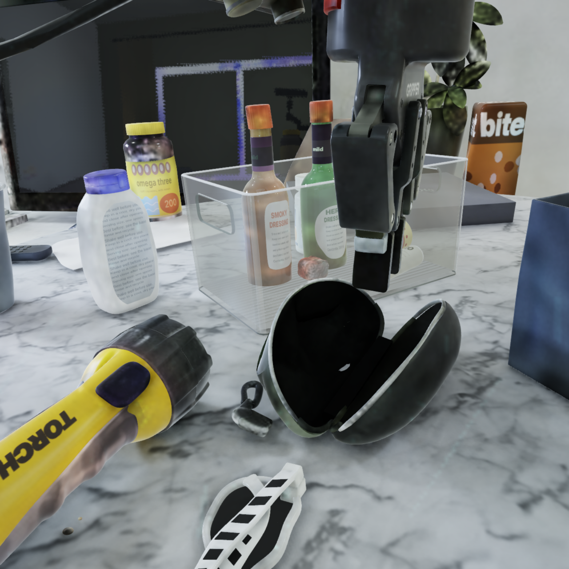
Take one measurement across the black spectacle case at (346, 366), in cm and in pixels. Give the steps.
Real size ≈ 10.6 cm
Edges: (261, 350), (441, 385)
Apparent size = √((441 - 261)² + (385 - 350)²) = 183 px
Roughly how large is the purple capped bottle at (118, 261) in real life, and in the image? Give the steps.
Real size ≈ 11.6 cm
Edges: (109, 193), (126, 311)
Apparent size = √((126 - 109)² + (311 - 193)²) = 119 px
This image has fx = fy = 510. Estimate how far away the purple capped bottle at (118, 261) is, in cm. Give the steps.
Depth = focal length · real size / apparent size = 510 · 11.6 / 119 = 49.7 cm
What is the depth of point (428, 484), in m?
0.27
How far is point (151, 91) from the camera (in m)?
1.31
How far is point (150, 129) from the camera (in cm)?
79.3
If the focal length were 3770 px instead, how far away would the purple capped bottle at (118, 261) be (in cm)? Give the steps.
Depth = focal length · real size / apparent size = 3770 · 11.6 / 119 = 367.5 cm
